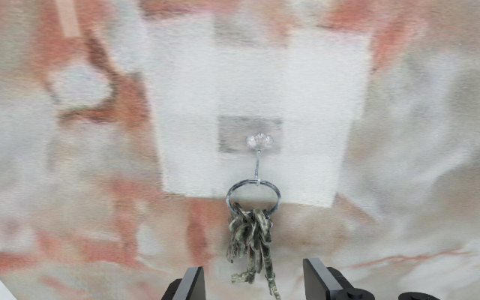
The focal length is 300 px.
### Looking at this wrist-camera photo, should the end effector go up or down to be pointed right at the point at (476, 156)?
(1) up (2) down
(1) up

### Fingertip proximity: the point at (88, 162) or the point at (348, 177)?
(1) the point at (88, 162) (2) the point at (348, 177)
(2) the point at (348, 177)

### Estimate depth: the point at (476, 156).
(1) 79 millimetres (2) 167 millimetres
(2) 167 millimetres

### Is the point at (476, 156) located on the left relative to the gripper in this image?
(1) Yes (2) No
(2) No

